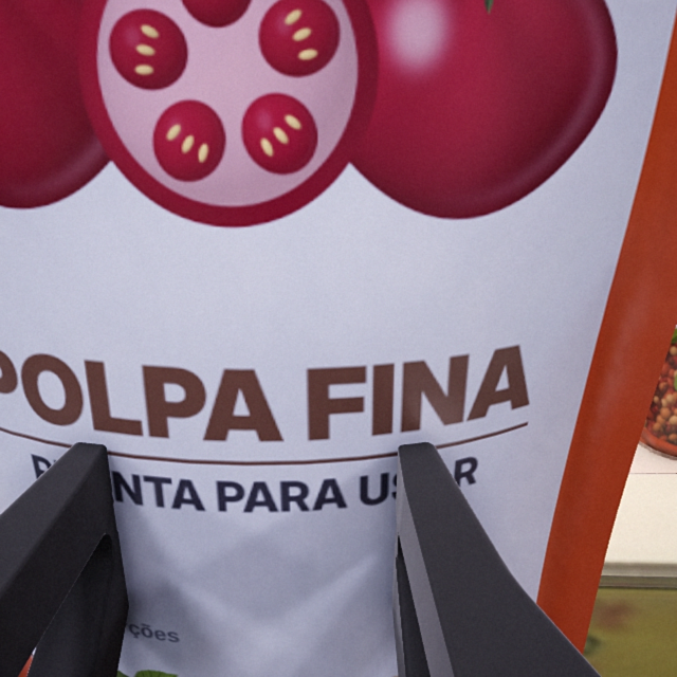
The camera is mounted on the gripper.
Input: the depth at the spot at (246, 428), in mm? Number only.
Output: 84
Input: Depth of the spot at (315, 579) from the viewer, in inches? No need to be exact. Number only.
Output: 4
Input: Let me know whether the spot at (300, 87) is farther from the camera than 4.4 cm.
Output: Yes.
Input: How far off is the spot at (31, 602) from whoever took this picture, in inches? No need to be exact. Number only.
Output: 3
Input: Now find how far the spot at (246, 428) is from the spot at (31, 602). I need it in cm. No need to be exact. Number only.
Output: 3
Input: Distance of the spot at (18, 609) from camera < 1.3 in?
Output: No.
